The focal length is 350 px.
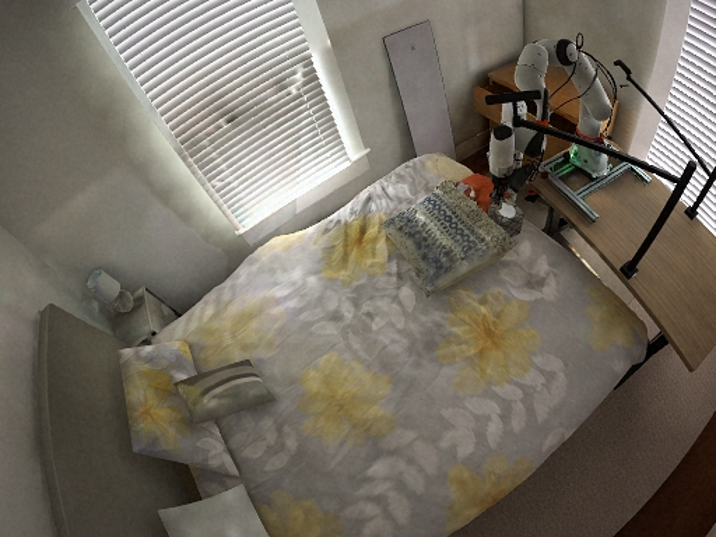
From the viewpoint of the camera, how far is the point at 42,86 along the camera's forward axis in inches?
35.75

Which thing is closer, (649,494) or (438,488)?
(438,488)

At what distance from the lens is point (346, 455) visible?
1.14 m

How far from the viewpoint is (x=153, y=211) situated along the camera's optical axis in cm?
163.0

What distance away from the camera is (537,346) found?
1.19 meters

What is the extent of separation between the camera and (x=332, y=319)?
1467 mm

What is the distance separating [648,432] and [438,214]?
170.6 cm

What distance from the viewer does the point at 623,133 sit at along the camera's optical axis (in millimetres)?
1820

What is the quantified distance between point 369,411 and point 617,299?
110.4cm

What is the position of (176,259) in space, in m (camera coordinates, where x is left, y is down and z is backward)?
(1.076, -0.054, -1.906)

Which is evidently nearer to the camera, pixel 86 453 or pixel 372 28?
pixel 86 453

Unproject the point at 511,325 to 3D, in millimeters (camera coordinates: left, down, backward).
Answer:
(-592, 219, -1264)

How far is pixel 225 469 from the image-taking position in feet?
3.77

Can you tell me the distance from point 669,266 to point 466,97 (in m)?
1.77

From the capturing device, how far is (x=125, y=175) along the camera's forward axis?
1416 millimetres

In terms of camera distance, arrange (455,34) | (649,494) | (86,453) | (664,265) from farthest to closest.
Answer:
(455,34) → (649,494) → (664,265) → (86,453)

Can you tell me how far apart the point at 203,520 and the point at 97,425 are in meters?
0.58
